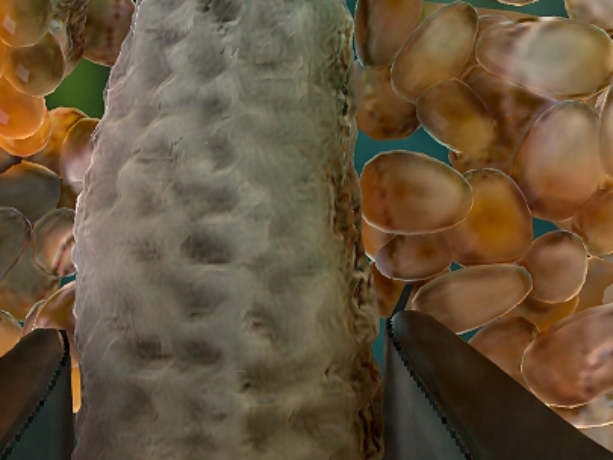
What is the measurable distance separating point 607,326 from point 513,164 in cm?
1.9

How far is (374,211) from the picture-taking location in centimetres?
11.6

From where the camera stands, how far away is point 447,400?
81 millimetres

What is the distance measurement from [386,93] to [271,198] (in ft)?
0.102

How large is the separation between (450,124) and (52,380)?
0.165ft

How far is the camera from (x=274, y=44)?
0.326 ft

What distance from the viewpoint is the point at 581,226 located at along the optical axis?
4.72 inches

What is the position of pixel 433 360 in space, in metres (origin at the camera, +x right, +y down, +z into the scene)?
(0.010, 0.010, 0.090)

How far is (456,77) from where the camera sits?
121 mm

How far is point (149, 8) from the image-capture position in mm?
102

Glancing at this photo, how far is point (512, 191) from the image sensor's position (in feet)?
0.386

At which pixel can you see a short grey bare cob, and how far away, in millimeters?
[203,208], 95 millimeters

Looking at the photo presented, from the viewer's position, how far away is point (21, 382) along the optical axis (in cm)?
8.8

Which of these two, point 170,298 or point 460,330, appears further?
point 460,330

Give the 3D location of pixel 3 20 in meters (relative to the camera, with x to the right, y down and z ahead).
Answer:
(-0.025, -0.018, 0.095)

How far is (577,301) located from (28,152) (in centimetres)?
5.9

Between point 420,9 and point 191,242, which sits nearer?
point 191,242
